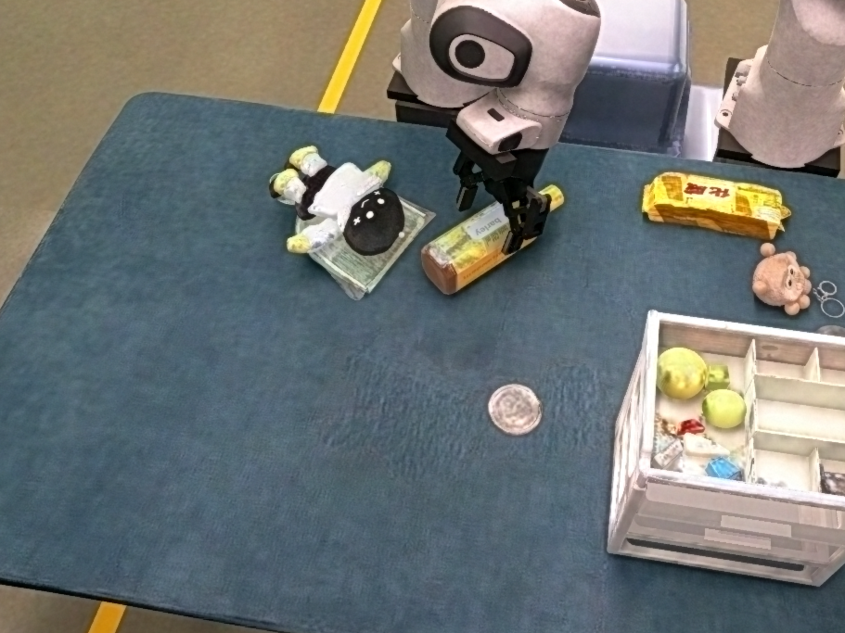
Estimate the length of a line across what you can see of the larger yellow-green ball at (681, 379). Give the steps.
Actual span ≈ 4.7 cm
Endpoints: (681, 347), (681, 399)
Apparent span = 399 − 347 = 52 px
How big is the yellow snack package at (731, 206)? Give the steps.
Actual span ≈ 19.3 cm
Endpoints: (643, 192), (787, 216)
Apparent span = √((787 − 643)² + (216 − 192)²) = 146 px
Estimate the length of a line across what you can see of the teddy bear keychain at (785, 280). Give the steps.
Actual span ≈ 7.2 cm
Endpoints: (755, 269), (810, 290)
Apparent span = √((810 − 755)² + (290 − 269)²) = 59 px
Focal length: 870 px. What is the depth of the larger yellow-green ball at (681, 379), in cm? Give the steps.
Depth = focal length × actual span ÷ apparent span = 870 × 4.7 ÷ 52 = 78.6 cm
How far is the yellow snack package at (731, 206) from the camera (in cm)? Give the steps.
Depth = focal length × actual span ÷ apparent span = 870 × 19.3 ÷ 146 = 115.0 cm
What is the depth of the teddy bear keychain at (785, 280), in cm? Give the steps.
Depth = focal length × actual span ÷ apparent span = 870 × 7.2 ÷ 59 = 106.2 cm
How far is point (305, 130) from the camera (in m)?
1.293
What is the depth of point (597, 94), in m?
1.390
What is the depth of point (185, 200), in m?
1.211
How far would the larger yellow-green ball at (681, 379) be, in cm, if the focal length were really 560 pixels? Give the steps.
Depth = focal length × actual span ÷ apparent span = 560 × 4.7 ÷ 52 = 50.6 cm
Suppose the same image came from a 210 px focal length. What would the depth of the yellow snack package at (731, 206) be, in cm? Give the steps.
Depth = focal length × actual span ÷ apparent span = 210 × 19.3 ÷ 146 = 27.8 cm
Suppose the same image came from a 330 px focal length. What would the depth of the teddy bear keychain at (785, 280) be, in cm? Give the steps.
Depth = focal length × actual span ÷ apparent span = 330 × 7.2 ÷ 59 = 40.3 cm
